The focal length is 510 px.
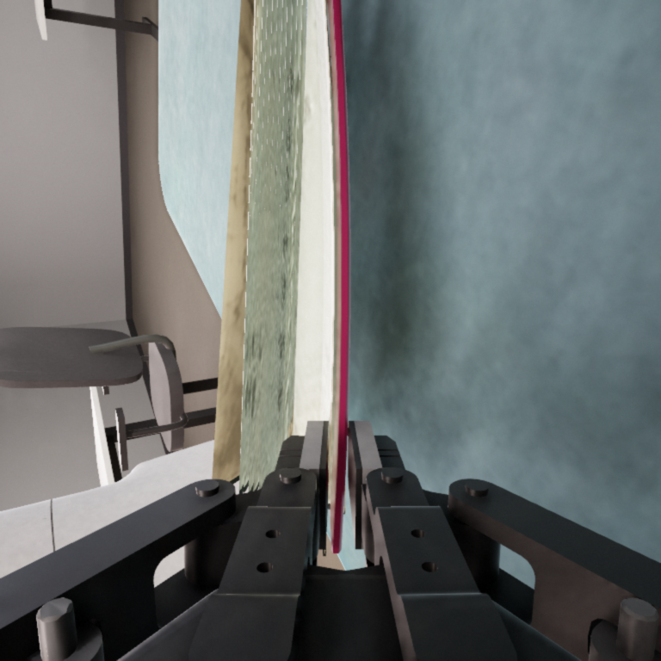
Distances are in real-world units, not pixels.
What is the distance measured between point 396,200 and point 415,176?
0.047 feet

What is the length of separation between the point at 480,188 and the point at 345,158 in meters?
0.04

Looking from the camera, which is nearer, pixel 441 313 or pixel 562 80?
pixel 562 80

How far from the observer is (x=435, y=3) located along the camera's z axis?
0.562 feet

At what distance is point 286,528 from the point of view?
3.49 inches

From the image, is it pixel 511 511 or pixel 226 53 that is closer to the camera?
pixel 511 511

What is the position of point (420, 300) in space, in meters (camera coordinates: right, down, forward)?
(0.035, -0.012, 0.197)

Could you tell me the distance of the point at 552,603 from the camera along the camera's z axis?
0.301 ft

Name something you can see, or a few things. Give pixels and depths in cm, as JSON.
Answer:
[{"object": "folding hand fan", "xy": [274, 234], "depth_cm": 18.1}]

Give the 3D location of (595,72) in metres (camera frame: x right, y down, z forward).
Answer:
(0.066, -0.064, 0.126)

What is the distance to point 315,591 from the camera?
8.2 cm

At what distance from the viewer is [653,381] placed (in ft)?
0.40

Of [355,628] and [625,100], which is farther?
[625,100]

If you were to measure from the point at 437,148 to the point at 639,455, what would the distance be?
11.6 cm

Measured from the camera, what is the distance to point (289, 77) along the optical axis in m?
0.18

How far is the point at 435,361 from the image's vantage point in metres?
0.19

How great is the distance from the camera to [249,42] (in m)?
0.18

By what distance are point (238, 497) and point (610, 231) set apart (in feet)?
0.37
